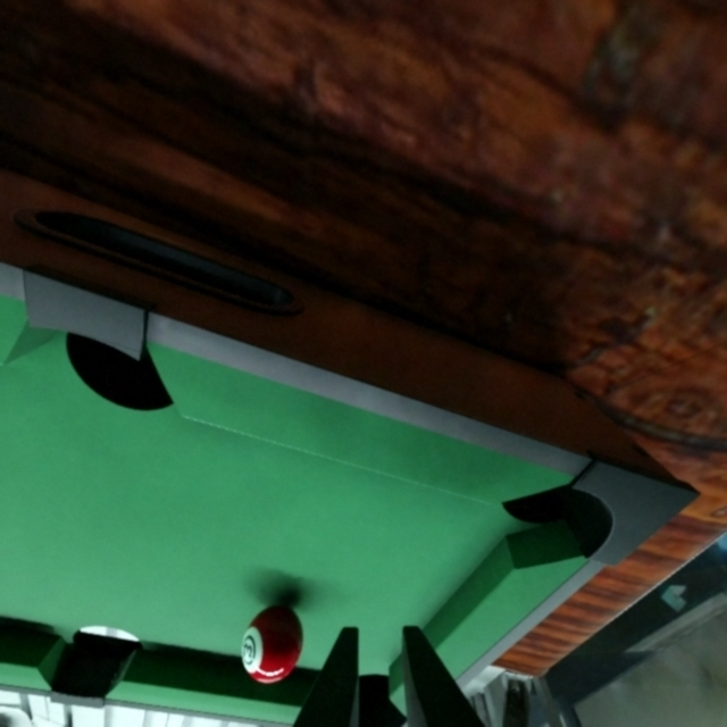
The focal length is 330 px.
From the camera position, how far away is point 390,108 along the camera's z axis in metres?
0.115

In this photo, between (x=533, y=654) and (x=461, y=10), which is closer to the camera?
(x=461, y=10)

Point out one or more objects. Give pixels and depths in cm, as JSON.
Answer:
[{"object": "red pool ball", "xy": [273, 656], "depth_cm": 12.9}]

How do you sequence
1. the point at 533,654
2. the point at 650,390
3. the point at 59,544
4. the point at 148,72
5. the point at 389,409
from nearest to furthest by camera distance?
the point at 389,409
the point at 148,72
the point at 59,544
the point at 650,390
the point at 533,654

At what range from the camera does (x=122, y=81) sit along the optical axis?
11.1 centimetres

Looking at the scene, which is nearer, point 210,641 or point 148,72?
point 148,72

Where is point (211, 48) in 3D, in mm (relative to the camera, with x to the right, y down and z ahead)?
(-50, -103, 107)

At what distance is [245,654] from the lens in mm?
132

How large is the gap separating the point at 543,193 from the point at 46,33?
17.8cm

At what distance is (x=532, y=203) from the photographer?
5.06 inches

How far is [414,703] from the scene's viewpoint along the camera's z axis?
6.3 cm

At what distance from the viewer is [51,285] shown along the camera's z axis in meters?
0.070

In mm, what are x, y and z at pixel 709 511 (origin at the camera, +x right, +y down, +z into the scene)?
(219, 94, 207)

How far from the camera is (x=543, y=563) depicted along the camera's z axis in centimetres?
11.9

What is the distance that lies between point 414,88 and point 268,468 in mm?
141

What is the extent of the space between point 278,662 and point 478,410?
129 mm

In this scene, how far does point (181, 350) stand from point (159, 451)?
0.175 ft

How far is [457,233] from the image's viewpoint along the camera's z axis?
133mm
